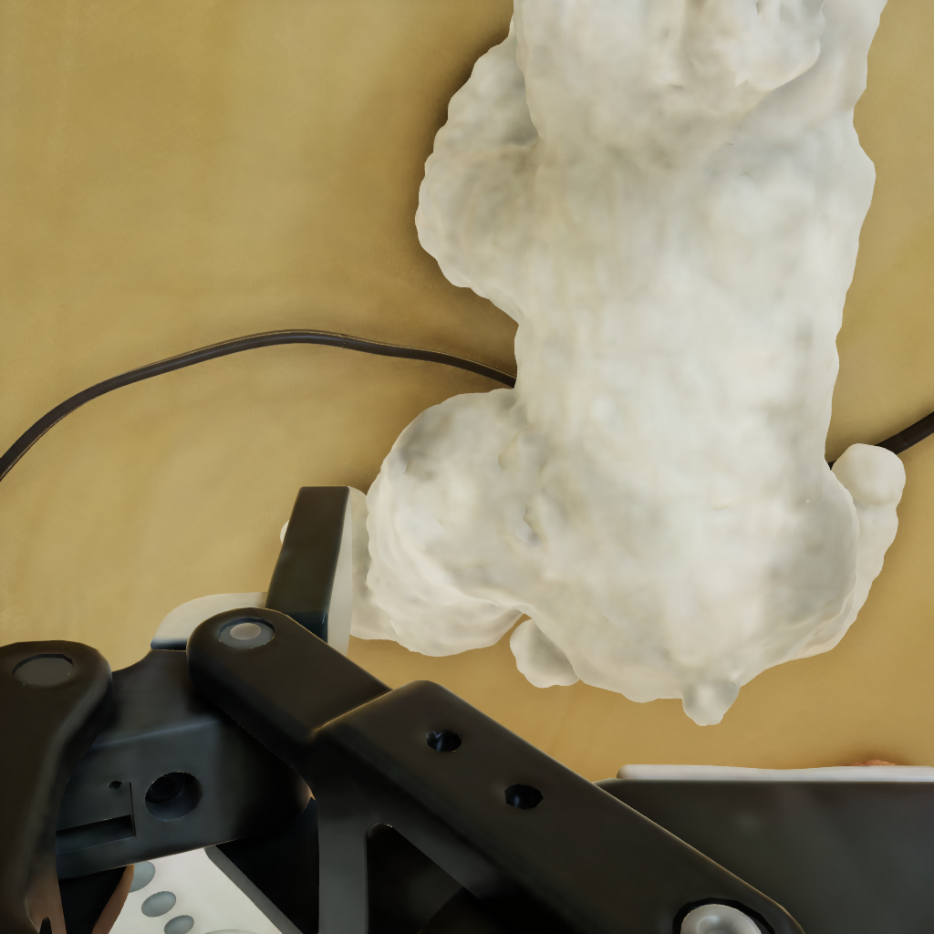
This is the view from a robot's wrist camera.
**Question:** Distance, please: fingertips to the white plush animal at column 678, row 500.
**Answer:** Roughly 2.7 centimeters.

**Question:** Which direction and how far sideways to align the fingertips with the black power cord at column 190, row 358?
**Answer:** Left 8.2 centimeters.

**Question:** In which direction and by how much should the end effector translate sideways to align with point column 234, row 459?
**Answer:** Left 8.1 centimeters.

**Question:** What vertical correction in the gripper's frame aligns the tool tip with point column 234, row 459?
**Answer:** Down 3.1 centimeters.

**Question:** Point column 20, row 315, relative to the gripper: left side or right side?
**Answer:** Left.

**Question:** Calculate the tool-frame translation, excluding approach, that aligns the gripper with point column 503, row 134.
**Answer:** Left 1.6 centimeters / up 4.8 centimeters.

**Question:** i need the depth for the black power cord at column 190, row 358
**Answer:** Roughly 22.9 centimeters.

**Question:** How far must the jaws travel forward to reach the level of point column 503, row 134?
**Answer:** Roughly 8.1 centimeters.

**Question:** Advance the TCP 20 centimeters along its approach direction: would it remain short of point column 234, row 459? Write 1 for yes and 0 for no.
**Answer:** 0

